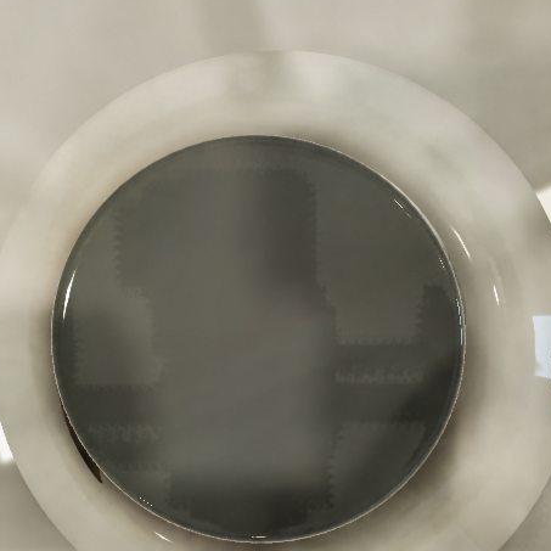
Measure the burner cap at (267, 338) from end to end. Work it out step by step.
Physical span ≈ 6.7 cm
Endpoints: (51, 338), (465, 338)
Apparent span = 465 − 51 = 414 px
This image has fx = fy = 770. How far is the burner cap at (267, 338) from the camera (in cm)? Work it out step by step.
Depth = focal length × physical span ÷ apparent span = 770 × 6.7 ÷ 414 = 12.5 cm
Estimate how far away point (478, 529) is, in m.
0.136
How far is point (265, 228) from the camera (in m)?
0.124
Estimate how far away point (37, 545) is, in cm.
14.1
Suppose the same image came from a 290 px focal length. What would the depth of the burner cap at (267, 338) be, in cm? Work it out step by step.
Depth = focal length × physical span ÷ apparent span = 290 × 6.7 ÷ 414 = 4.7 cm
